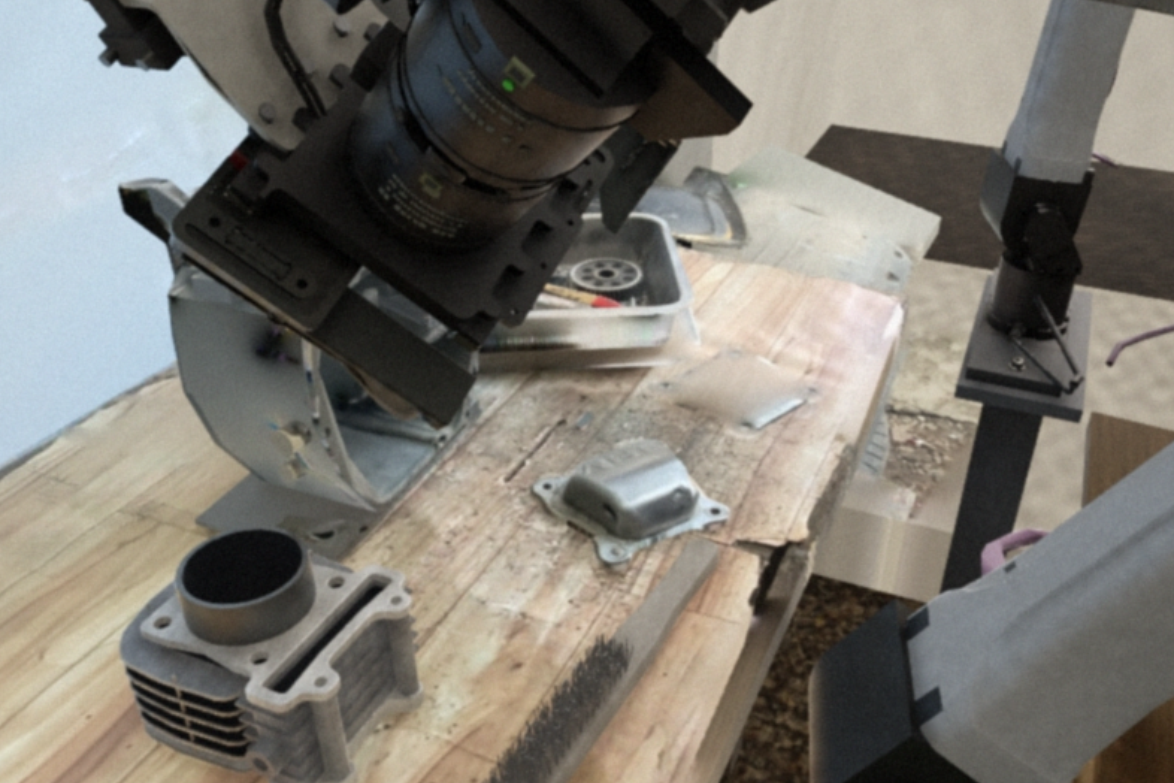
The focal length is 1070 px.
Q: Could a parallel gripper set to 7 cm close around the grey finned cylinder?
A: nope
Q: How far is the silver valve cover at column 648, row 478 to the grey finned cylinder at column 305, row 655?
A: Close to 25 cm.
Q: Work out which of the grey finned cylinder and the silver valve cover is closer to the camera.
A: The closer one is the grey finned cylinder.
